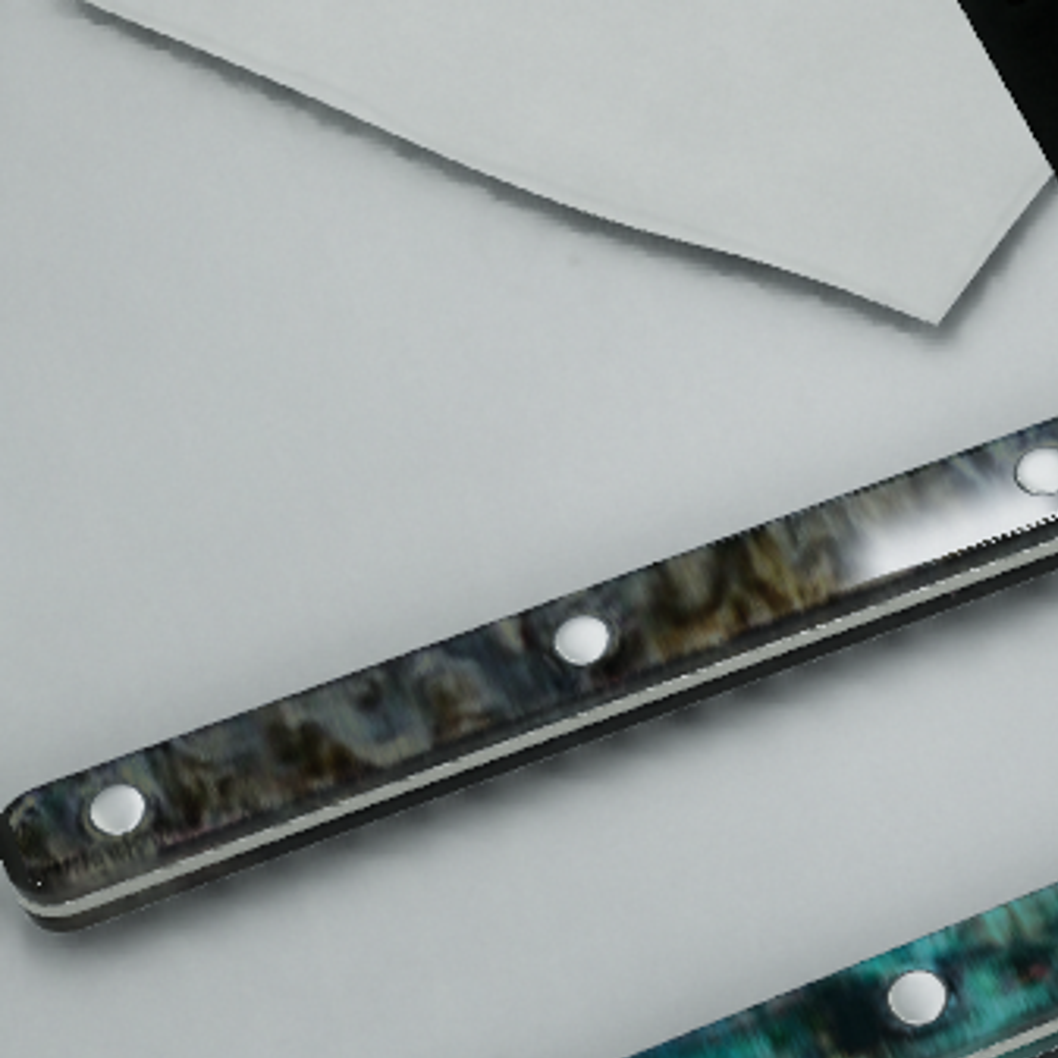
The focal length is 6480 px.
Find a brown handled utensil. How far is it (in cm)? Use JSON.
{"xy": [412, 748], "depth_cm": 60.2}
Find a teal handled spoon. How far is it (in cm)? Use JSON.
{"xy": [918, 1040], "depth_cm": 57.6}
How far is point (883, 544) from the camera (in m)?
0.608
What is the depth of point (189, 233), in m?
0.650
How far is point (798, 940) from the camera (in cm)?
59.6
